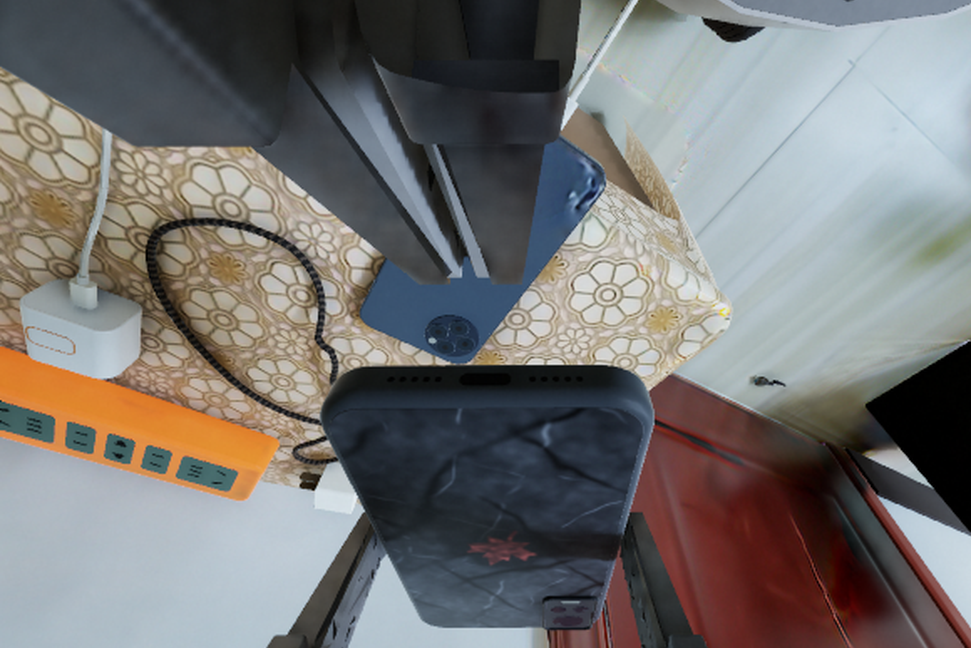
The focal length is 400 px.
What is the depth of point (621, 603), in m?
0.450
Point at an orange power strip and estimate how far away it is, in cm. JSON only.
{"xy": [52, 417], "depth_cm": 24.9}
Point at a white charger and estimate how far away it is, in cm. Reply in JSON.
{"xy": [106, 334], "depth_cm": 21.2}
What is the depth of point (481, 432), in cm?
8.8
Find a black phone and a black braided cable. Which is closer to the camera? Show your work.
Black phone: at (461, 526), depth ~ 11.4 cm
Black braided cable: at (158, 283), depth ~ 22.0 cm
Depths: 11.4 < 22.0
Closer to the camera: black phone
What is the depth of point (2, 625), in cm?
24.1
